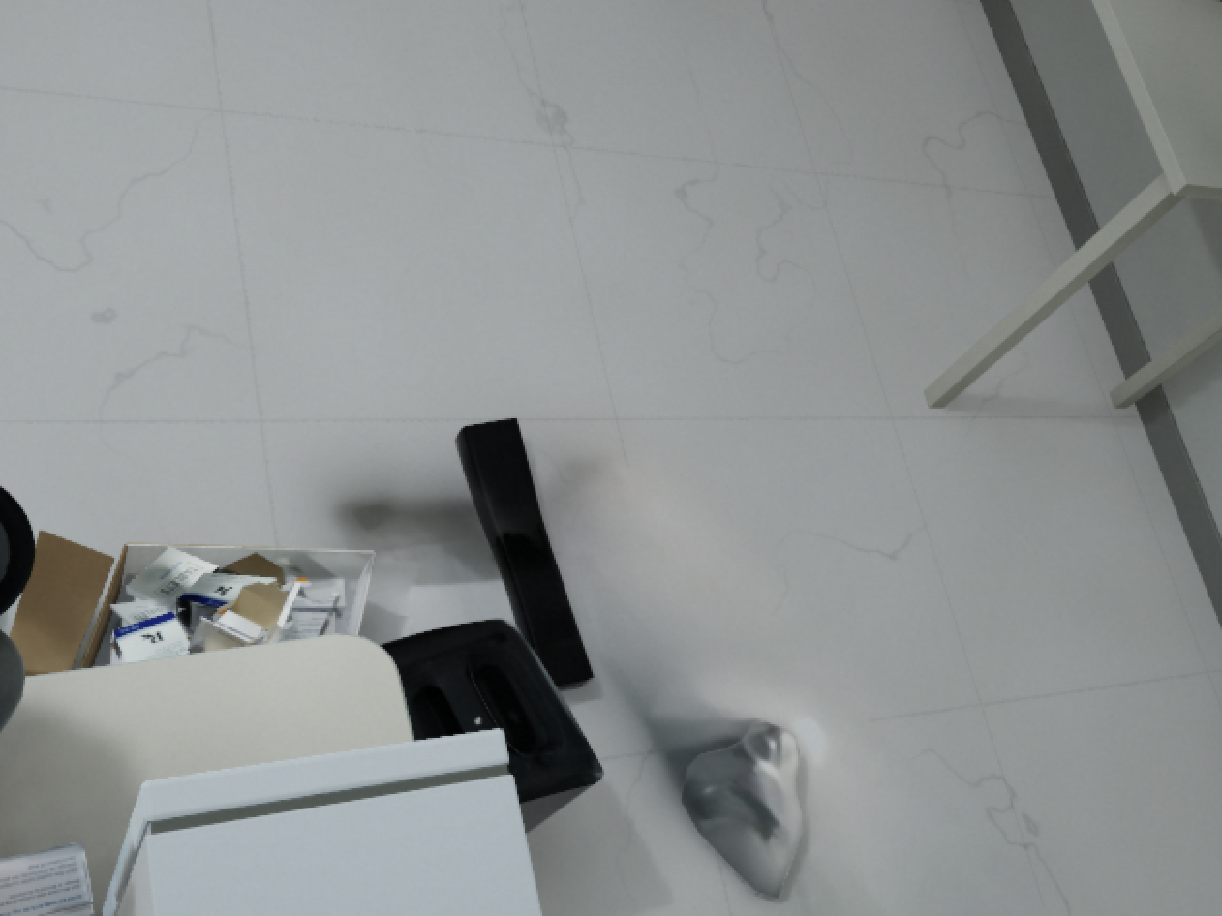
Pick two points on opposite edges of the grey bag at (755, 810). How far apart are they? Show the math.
Actual size ≈ 18.6 cm
Opposite edges: (686, 810), (801, 810)
Apparent size = 801 - 686 = 115 px
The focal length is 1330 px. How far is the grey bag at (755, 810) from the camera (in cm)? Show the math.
Distance = focal length * actual size / apparent size = 1330 * 18.6 / 115 = 215.1 cm
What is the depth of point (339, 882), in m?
0.713
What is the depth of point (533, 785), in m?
1.689
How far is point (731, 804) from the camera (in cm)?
207.6
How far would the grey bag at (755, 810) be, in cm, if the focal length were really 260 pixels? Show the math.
Distance = focal length * actual size / apparent size = 260 * 18.6 / 115 = 42.1 cm
